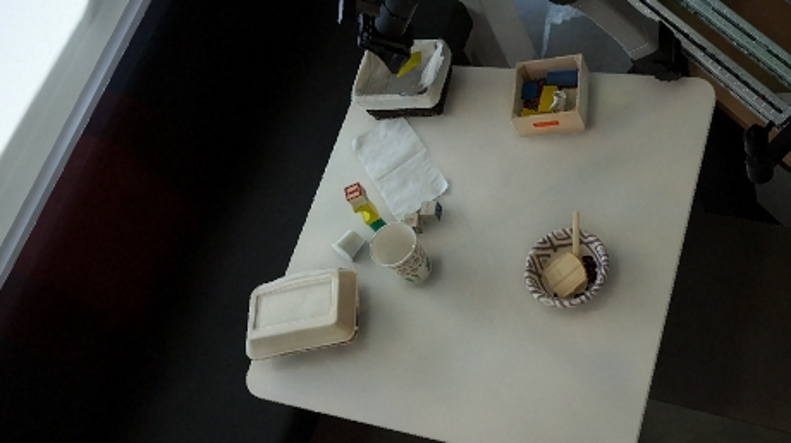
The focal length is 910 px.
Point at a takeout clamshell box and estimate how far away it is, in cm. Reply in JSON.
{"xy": [277, 308], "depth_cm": 169.4}
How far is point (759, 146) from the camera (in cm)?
122.3
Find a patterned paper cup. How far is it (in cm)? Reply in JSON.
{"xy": [394, 254], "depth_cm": 169.8}
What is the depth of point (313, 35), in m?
2.438
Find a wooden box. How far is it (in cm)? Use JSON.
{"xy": [544, 124], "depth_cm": 171.9}
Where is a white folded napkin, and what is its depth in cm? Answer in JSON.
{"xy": [380, 153], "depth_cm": 186.2}
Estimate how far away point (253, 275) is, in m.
2.163
